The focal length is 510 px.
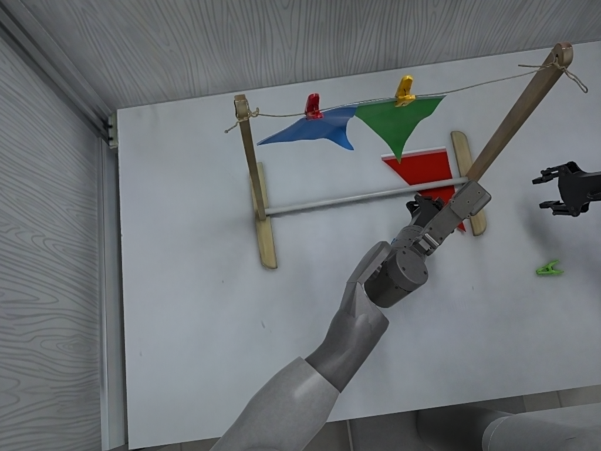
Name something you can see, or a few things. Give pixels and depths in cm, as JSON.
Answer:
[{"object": "green triangle flag", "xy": [394, 133], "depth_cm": 76.0}, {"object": "blue triangle flag", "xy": [300, 129], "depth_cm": 67.1}, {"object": "yellow clip", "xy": [404, 90], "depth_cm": 62.9}, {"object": "wooden stand", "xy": [554, 73], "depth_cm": 62.2}, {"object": "red clip", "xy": [309, 108], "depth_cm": 61.0}]

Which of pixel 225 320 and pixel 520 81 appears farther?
pixel 520 81

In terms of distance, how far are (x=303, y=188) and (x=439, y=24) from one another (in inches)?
16.40

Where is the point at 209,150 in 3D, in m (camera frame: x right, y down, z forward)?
(-0.192, -0.159, 1.091)

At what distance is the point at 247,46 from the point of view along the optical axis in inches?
39.07

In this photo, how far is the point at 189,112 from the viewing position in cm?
111.9

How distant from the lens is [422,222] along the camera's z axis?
2.748 feet

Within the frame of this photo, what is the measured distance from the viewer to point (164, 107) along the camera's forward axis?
1125mm

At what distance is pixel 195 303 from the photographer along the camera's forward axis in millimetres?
1002

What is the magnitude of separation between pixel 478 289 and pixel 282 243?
0.388m

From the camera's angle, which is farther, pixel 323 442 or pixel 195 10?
pixel 323 442

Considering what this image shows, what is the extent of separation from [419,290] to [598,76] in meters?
0.613

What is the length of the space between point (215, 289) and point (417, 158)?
1.606 ft

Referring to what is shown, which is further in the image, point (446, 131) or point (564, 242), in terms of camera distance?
point (446, 131)

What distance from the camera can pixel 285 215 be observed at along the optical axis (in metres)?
1.044

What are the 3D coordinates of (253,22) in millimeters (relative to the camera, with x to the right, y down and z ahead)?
(-85, -367, 929)

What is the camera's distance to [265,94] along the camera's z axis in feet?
3.683

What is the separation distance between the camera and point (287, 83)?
1.127 metres
